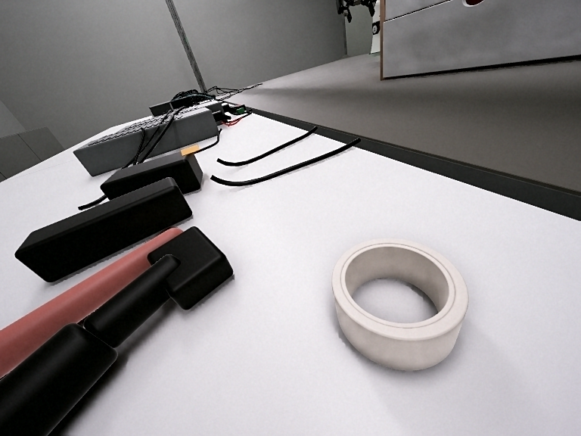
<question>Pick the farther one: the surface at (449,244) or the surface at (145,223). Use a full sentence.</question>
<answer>Between the surface at (449,244) and the surface at (145,223), the greater distance from the camera belongs to the surface at (145,223).</answer>
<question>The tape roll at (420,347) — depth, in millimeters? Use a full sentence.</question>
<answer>The camera is separated from the tape roll at (420,347) by 63 mm.</answer>
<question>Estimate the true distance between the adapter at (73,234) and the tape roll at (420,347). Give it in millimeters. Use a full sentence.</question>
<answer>The adapter at (73,234) and the tape roll at (420,347) are 204 mm apart.</answer>
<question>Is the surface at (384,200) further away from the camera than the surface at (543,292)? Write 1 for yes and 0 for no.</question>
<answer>1</answer>
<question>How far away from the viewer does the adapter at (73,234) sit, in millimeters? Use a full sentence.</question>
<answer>The distance between the lens and the adapter at (73,234) is 152 mm.</answer>
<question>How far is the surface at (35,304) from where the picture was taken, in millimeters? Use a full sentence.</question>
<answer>The estimated depth of the surface at (35,304) from the camera is 144 mm.</answer>
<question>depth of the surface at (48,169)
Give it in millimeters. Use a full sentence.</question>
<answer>The surface at (48,169) appears at a camera distance of 602 mm.</answer>
